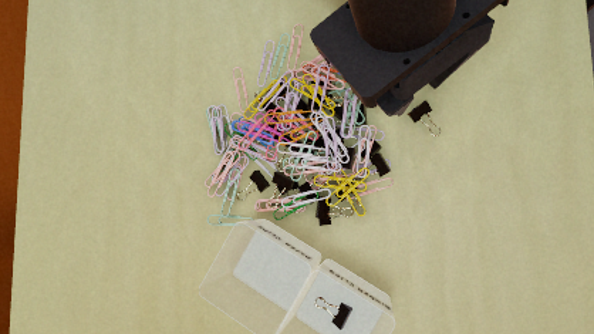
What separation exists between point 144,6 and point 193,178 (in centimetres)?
20.3

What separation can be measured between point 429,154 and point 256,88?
0.186m

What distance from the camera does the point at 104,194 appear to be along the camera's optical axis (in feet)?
1.189

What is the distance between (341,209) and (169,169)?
0.611 ft

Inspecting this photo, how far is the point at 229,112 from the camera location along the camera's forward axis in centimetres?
33.0

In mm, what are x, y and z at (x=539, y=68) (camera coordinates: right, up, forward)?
(223, 90, 250)

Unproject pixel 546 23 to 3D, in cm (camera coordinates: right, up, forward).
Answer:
(23.1, 13.2, 25.1)

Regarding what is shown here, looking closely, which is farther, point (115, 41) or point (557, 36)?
point (115, 41)

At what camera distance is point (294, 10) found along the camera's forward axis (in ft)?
1.050

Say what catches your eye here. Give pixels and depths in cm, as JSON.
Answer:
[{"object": "clear container", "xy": [245, 289], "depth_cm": 29.8}]

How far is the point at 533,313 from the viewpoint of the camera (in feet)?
0.773

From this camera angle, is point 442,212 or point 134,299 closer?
point 442,212

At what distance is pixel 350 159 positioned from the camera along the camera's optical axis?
27.5 centimetres

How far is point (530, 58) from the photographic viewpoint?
25.2 cm

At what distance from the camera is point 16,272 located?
38.4 cm

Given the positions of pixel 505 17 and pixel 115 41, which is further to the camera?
pixel 115 41

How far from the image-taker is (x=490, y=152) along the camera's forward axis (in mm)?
256

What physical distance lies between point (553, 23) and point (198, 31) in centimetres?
35.2
